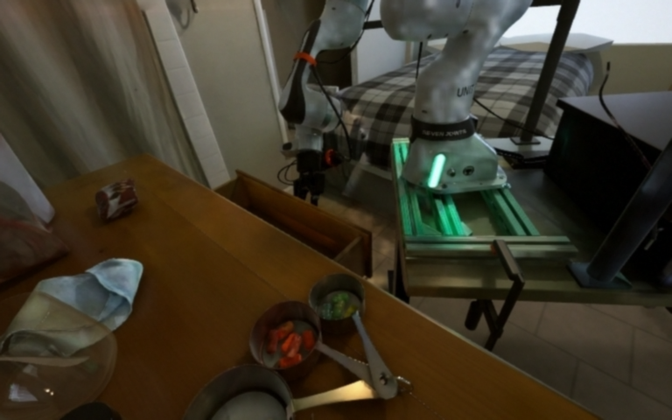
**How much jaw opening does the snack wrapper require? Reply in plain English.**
Roughly 7.6 cm.

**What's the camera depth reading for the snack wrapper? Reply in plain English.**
Close to 50.9 cm.

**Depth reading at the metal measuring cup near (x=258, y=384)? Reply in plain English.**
Its depth is about 25.3 cm.

